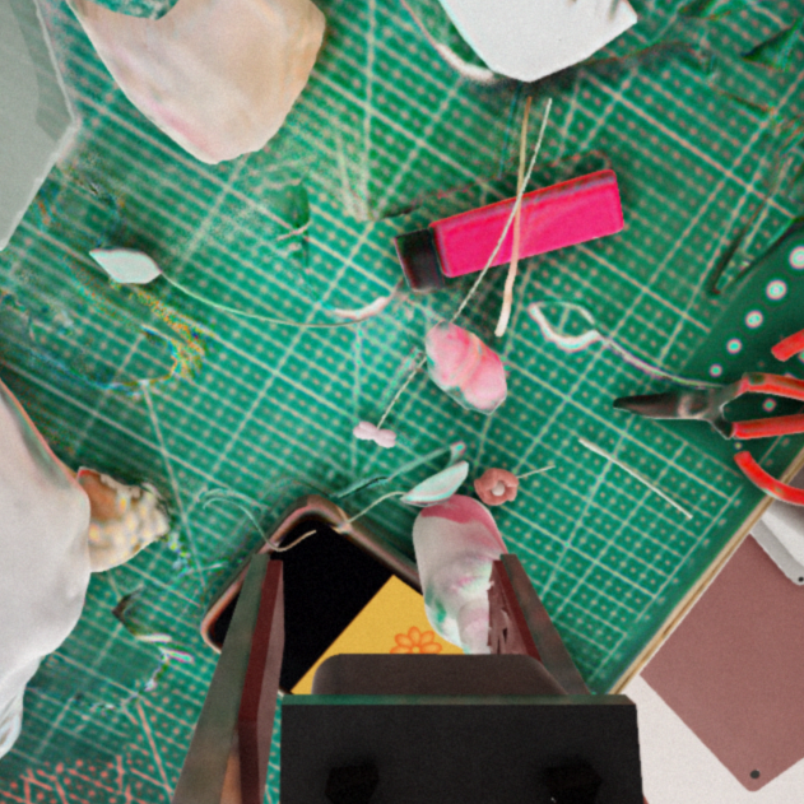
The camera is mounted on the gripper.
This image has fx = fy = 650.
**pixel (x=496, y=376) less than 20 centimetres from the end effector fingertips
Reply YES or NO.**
YES.

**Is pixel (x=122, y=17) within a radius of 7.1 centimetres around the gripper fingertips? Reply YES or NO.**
NO.

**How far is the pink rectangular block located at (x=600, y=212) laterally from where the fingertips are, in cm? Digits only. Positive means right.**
+8.1

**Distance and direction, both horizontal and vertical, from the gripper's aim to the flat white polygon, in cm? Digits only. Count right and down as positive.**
+4.1, -14.9

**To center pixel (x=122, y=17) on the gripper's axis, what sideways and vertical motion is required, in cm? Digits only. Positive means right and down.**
-7.0, -13.5

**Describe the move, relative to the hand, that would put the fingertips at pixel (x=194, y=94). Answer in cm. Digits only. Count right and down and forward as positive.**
-5.3, -11.5, +7.3

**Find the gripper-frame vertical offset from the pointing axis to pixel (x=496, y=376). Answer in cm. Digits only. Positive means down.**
-2.2

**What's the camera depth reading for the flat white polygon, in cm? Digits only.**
22.2

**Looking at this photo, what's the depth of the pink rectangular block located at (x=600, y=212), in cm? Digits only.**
22.8

